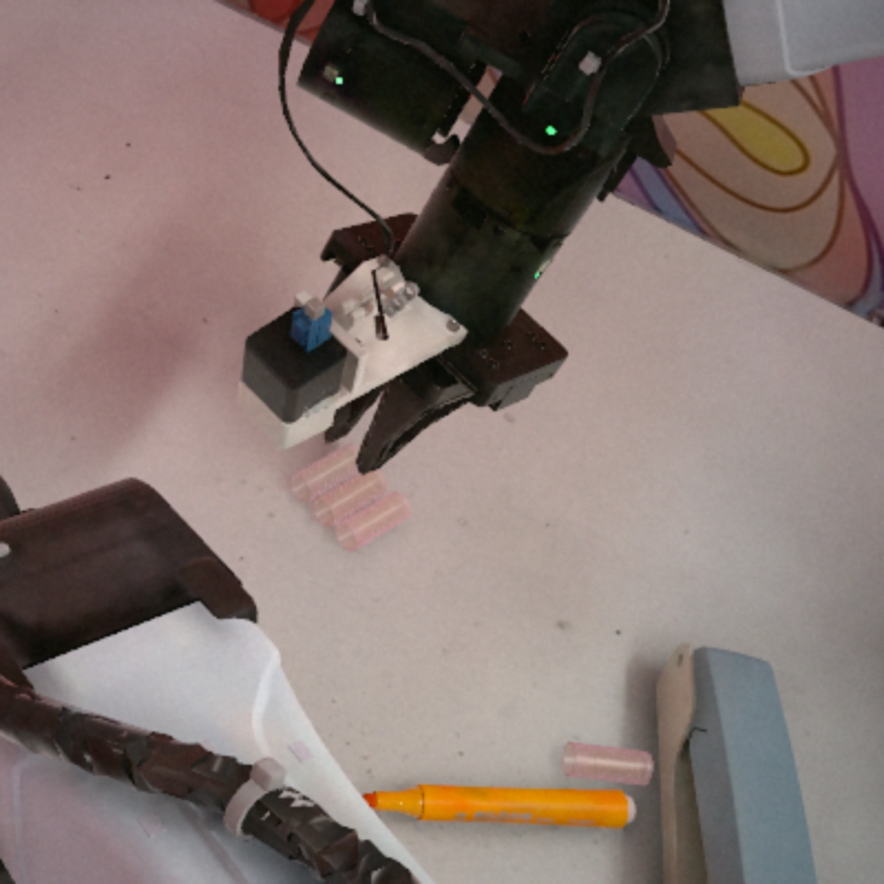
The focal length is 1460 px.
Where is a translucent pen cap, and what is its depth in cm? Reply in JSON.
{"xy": [584, 763], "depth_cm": 64.1}
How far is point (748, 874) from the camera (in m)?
0.570
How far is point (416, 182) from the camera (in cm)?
86.4
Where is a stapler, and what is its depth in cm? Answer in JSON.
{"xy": [725, 829], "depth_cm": 59.2}
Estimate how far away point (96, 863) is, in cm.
27.2
